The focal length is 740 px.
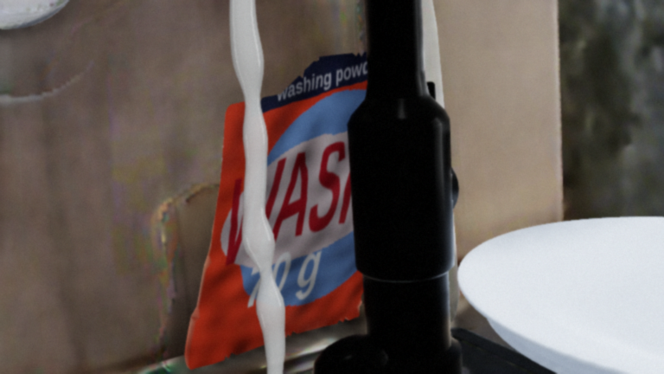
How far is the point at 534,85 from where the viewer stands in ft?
1.67

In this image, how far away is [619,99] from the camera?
59.0cm

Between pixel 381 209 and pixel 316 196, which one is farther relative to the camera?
pixel 316 196

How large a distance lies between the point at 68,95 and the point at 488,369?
24.1 centimetres

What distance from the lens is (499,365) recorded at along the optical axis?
0.36 meters

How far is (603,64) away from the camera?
57.7 cm

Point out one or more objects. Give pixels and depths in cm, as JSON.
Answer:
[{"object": "black tap", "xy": [386, 168], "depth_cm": 31.6}]

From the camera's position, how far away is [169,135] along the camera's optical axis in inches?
15.24

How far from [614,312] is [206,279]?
0.20 meters

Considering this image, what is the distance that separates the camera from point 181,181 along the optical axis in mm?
394

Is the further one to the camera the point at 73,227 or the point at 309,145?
the point at 73,227

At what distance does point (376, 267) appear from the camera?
0.33 metres

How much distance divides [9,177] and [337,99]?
159 mm

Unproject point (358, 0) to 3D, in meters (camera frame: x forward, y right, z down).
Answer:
(0.382, 0.014, -0.096)

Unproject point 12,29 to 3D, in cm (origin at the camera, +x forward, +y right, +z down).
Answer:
(34.4, -14.8, -7.3)

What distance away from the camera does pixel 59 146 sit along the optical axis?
0.36m

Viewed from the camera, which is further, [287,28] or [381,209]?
[287,28]

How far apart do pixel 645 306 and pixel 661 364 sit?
9.8 centimetres
